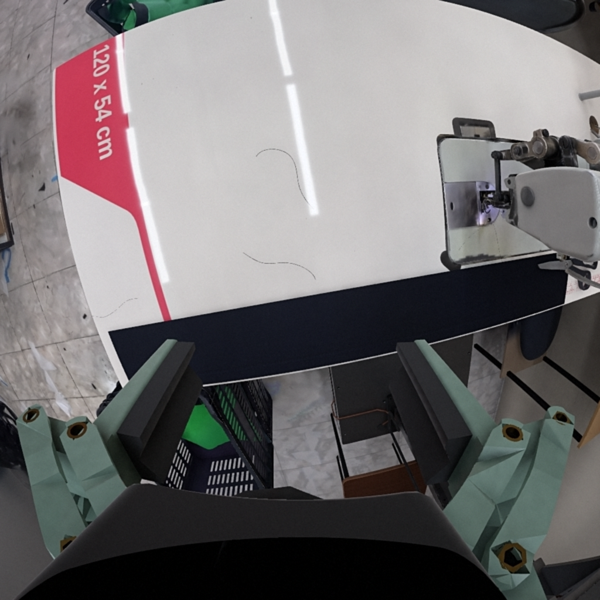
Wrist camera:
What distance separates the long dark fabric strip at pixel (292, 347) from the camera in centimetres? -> 39.6 centimetres
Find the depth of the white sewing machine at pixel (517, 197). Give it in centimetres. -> 23.8 centimetres
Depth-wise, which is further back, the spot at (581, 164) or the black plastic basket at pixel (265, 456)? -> the black plastic basket at pixel (265, 456)
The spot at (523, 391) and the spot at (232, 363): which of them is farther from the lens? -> the spot at (523, 391)
